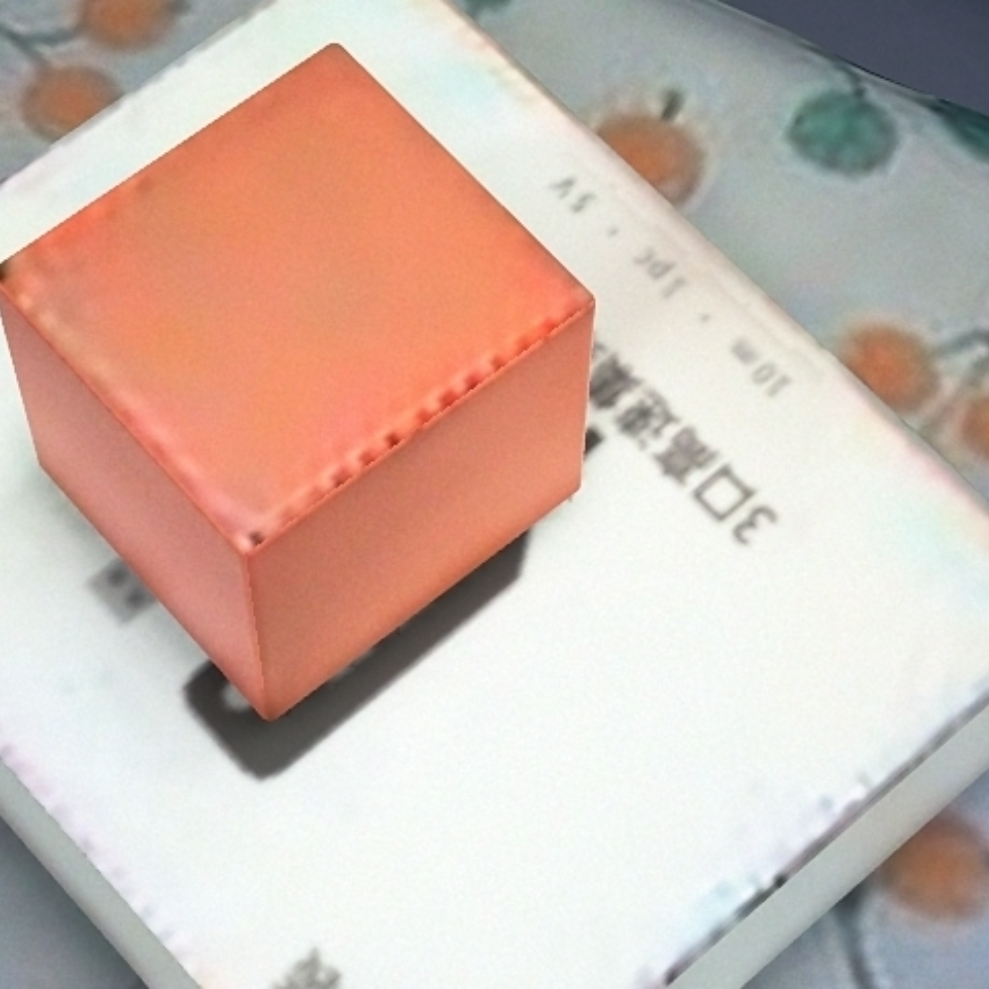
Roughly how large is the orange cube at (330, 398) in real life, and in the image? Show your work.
True span ≈ 9.1 cm
Edges: (152, 162), (464, 576)
Span in the image = √((464 - 152)² + (576 - 162)²) = 518 px
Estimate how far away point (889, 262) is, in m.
0.62
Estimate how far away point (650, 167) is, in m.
0.63
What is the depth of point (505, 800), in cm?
51.0
